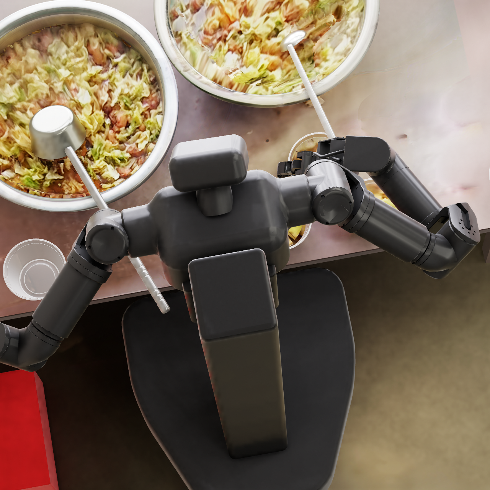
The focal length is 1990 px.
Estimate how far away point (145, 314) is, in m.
5.095
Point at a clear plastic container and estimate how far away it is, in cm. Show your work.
Location: (38, 269)
Opposite edges: (14, 293), (47, 241)
Size in pixels = √((47 - 14)² + (293 - 241)²) = 62 px
True size ≈ 14.4 cm
Distance = focal length × true size / size in pixels = 1990 × 14.4 / 62 = 462.2 cm
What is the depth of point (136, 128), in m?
4.646
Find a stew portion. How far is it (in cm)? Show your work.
Location: (139, 141)
Opposite edges: (135, 163), (139, 113)
Size in pixels = √((139 - 135)² + (163 - 113)²) = 50 px
True size ≈ 11.7 cm
Distance = focal length × true size / size in pixels = 1990 × 11.7 / 50 = 465.7 cm
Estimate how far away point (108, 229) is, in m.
3.915
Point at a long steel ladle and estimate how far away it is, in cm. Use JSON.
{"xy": [47, 124], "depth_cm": 456.2}
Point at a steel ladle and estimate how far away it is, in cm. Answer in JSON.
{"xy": [290, 40], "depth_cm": 460.9}
